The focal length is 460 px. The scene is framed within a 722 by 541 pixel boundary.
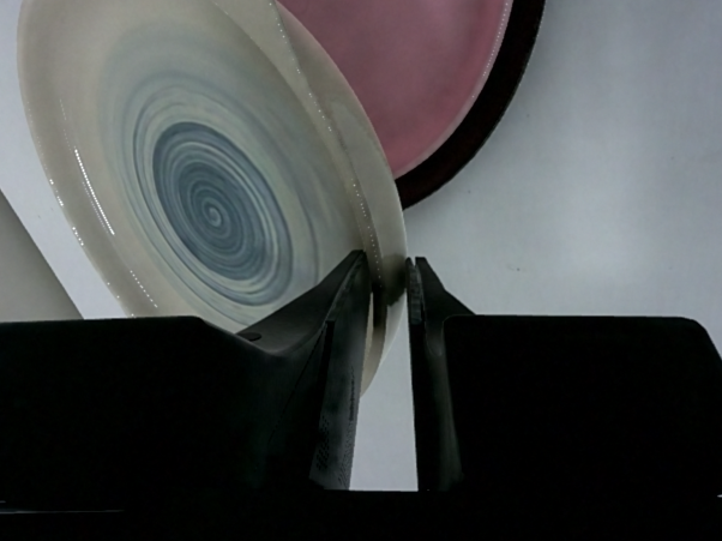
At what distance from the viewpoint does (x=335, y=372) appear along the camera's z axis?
9.1 cm

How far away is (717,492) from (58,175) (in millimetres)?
264

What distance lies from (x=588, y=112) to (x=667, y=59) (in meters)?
0.033

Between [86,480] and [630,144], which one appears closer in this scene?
[86,480]

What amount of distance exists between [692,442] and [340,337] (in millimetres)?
71

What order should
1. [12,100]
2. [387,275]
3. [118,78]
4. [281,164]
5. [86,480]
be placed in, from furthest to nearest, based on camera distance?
1. [12,100]
2. [118,78]
3. [281,164]
4. [387,275]
5. [86,480]

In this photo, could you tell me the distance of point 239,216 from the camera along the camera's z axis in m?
0.186

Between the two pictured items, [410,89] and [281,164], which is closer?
[281,164]

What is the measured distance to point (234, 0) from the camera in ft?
0.377

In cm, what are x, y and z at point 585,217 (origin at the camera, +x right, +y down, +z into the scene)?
(11.0, -2.6, 21.8)

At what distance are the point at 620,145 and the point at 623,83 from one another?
0.026 metres

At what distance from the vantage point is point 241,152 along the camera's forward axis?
16.7 centimetres

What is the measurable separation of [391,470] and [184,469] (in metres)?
0.395

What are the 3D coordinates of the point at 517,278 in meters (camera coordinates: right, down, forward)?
(0.087, 0.005, 0.251)

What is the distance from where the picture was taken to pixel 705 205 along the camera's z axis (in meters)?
0.193

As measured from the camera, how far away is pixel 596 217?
0.216 meters

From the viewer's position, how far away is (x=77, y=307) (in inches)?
18.61

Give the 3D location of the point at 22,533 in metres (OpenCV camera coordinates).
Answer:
(-0.021, 0.016, 0.030)

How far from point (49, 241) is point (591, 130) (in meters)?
0.445

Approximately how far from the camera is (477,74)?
0.169m

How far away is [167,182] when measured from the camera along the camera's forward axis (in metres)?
0.203

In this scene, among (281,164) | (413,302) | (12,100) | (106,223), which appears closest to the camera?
(413,302)
